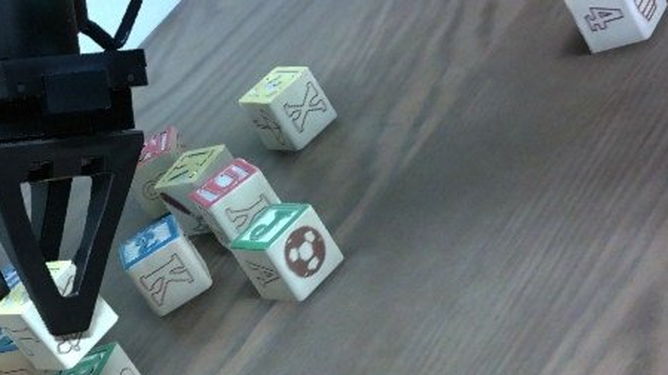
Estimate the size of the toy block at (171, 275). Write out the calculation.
True size ~ 4.0 cm
Edge pixels: (142, 232), (188, 301)
Size in the image = sqrt((188 - 142)**2 + (301 - 232)**2) = 83 px
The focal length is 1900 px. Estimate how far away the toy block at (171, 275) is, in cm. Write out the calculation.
Distance = focal length * true size / size in the image = 1900 * 4.0 / 83 = 91.6 cm
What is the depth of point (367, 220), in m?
0.84
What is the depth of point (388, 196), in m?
0.85
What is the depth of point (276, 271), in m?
0.80
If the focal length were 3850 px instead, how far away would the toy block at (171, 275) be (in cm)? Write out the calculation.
Distance = focal length * true size / size in the image = 3850 * 4.0 / 83 = 185.5 cm
